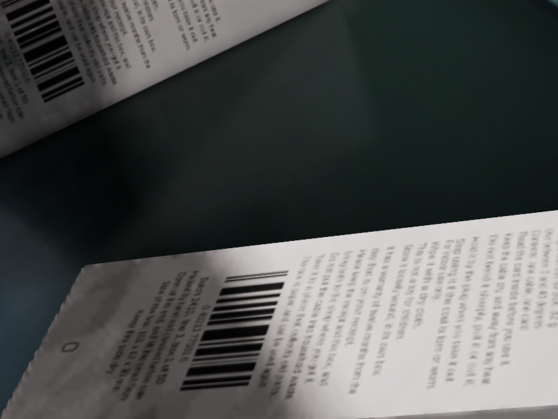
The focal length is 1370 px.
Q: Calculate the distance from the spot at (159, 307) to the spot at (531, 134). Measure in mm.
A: ~128 millimetres
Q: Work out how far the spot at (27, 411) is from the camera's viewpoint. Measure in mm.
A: ~291 millimetres
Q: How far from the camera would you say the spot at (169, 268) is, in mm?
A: ~322 millimetres
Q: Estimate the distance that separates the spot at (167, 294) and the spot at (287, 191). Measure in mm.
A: ~89 millimetres
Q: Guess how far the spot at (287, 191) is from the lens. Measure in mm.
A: ~394 millimetres
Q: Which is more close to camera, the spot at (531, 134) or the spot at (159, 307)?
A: The spot at (159, 307)
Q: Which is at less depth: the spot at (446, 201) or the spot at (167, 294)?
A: The spot at (167, 294)
